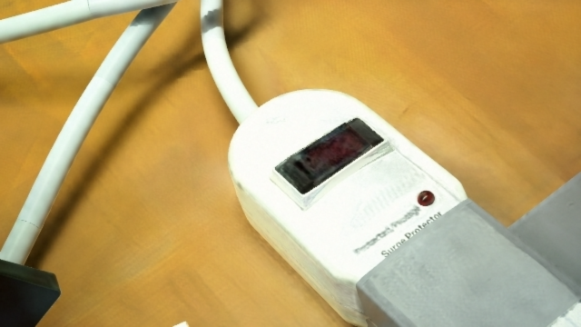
The depth of the surface at x=403, y=62 is 16.0 inches.
The depth of the white power cord at pixel x=105, y=74 is 15.3 inches.
The depth of the surface at x=221, y=207 is 14.7 inches.
The depth of the surface at x=19, y=16 is 15.8 inches.
The depth of the surface at x=263, y=311 is 13.5 inches.
The depth of the surface at x=192, y=9 is 17.7 inches.
The surface at x=152, y=223 sits 14.8 inches from the camera.
